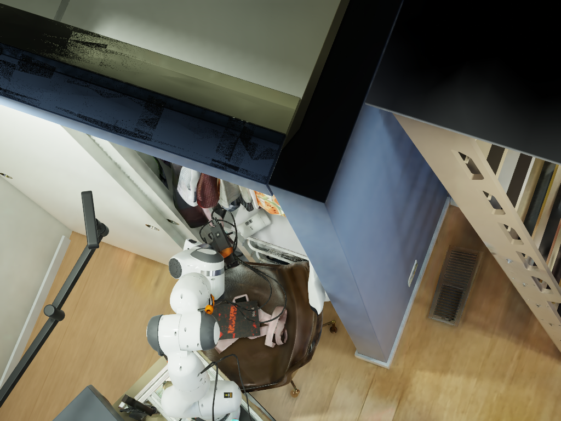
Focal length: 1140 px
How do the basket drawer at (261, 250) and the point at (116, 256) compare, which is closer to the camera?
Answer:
the basket drawer at (261, 250)
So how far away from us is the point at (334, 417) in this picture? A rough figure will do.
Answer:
4.8 m
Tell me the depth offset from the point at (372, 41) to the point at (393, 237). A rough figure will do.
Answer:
1.2 m
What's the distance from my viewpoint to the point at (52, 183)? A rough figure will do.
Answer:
4.0 m
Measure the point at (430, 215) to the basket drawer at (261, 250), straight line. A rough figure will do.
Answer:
0.7 m
